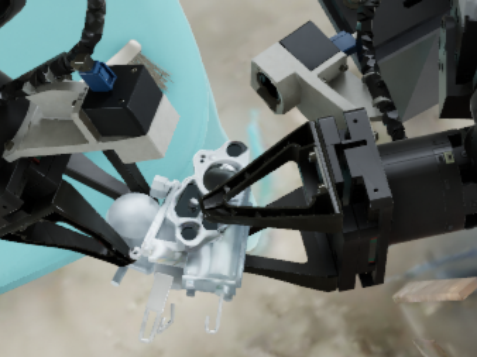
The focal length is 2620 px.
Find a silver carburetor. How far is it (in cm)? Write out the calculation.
Location: (182, 254)
Opposite edges: (129, 247), (248, 236)
Apparent size = √((248 − 129)² + (247 − 236)²) = 120 px
Physical size ≈ 6.8 cm
Depth = focal length × physical size ÷ apparent size = 2620 × 6.8 ÷ 120 = 148.5 cm
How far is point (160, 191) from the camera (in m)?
1.46
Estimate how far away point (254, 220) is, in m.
1.44
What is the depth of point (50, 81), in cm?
137.6
